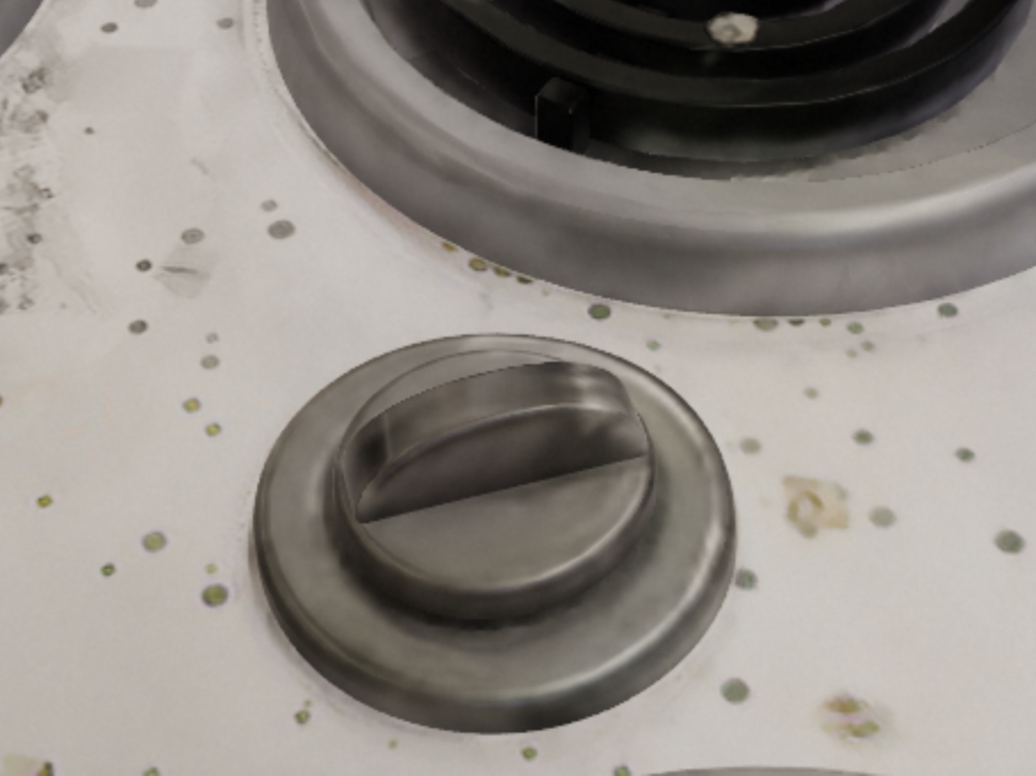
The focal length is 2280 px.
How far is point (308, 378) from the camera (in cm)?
27.2
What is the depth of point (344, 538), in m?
0.244
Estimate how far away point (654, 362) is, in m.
0.273
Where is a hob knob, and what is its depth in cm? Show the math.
Pixel: (486, 453)
Opposite edges: (333, 483), (655, 483)
Size in the image = 655 - 333 = 322 px
True size ≈ 3.5 cm
Depth = focal length × true size / size in the image = 2280 × 3.5 / 322 = 24.8 cm
